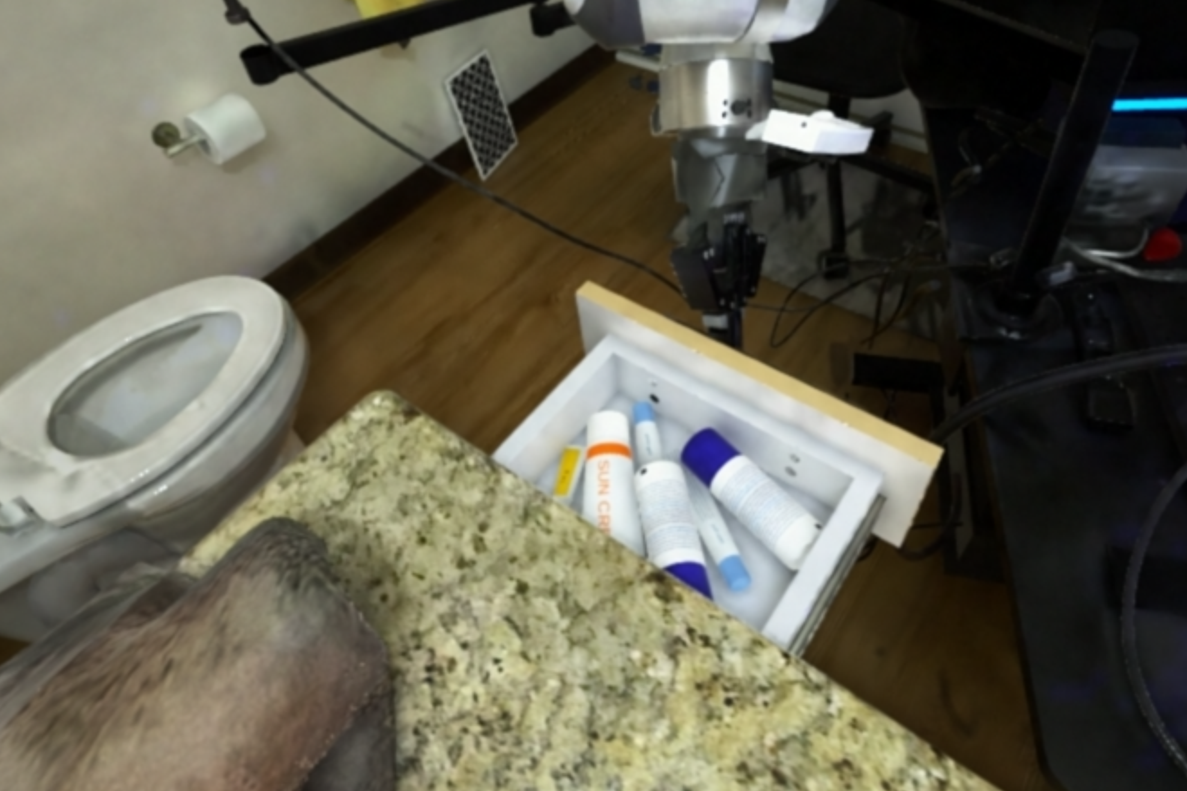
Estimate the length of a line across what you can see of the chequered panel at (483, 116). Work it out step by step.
Real span ≈ 27.3 cm
Edge pixels: (465, 65), (500, 160)
Span in pixels = √((500 - 465)² + (160 - 65)²) = 101 px
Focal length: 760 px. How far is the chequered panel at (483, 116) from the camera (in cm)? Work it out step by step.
Distance from the camera = focal length × real span / span in pixels = 760 × 27.3 / 101 = 205.4 cm
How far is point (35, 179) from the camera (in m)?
1.291
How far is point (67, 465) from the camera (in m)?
1.015
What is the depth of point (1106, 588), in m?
0.513
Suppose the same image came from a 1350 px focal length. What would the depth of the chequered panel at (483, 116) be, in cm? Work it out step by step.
Distance from the camera = focal length × real span / span in pixels = 1350 × 27.3 / 101 = 364.9 cm
